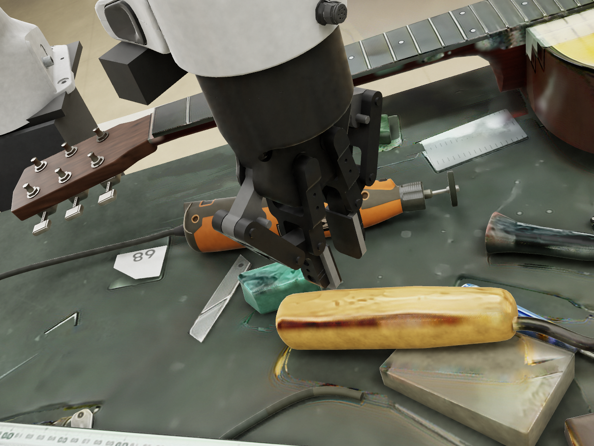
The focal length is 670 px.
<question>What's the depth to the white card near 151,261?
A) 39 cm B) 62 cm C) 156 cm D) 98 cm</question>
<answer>B)</answer>
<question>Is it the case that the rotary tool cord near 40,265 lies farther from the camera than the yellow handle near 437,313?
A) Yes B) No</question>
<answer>A)</answer>
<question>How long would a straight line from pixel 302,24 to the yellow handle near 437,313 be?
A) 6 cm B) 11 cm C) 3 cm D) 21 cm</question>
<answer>D)</answer>
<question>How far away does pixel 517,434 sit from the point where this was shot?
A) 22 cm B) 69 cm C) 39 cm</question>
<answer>C)</answer>
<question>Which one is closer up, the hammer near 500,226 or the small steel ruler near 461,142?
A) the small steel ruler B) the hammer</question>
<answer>B)</answer>
